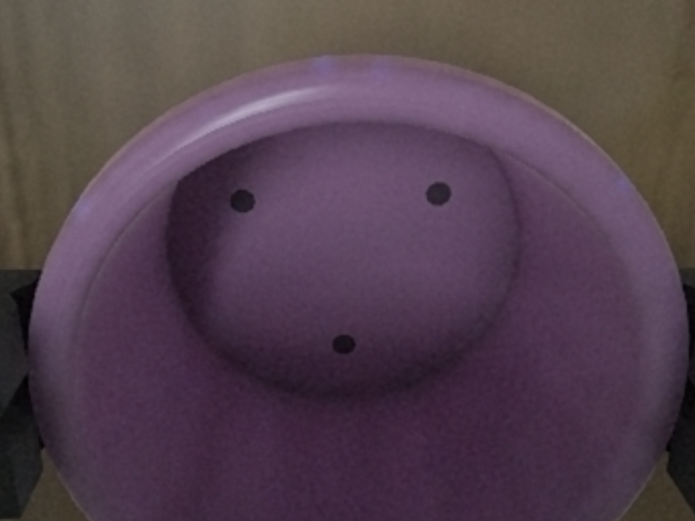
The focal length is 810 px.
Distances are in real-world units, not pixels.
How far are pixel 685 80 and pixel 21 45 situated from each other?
0.096 m

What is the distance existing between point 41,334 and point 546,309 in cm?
5.6

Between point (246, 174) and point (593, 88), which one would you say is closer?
point (246, 174)

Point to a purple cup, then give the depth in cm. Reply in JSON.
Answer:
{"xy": [371, 350], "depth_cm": 11.0}

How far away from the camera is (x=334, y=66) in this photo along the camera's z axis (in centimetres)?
6.2

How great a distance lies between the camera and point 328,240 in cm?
10.2

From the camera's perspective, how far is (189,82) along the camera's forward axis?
4.58 inches

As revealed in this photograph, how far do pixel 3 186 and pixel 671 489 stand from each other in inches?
4.97

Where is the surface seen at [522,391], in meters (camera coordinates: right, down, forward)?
(0.020, 0.015, 0.096)

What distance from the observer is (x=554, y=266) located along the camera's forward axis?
0.300 ft

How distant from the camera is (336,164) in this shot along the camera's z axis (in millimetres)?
98

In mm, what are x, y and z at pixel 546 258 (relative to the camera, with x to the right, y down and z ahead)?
(23, 0, 94)

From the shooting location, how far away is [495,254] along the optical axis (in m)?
0.104

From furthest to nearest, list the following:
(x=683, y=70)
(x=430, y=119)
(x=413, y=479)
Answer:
1. (x=683, y=70)
2. (x=413, y=479)
3. (x=430, y=119)

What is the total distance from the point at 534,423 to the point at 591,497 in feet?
0.042

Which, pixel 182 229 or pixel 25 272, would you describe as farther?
pixel 182 229

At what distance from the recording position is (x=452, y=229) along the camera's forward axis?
103 mm

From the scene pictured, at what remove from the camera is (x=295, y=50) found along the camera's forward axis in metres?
0.115
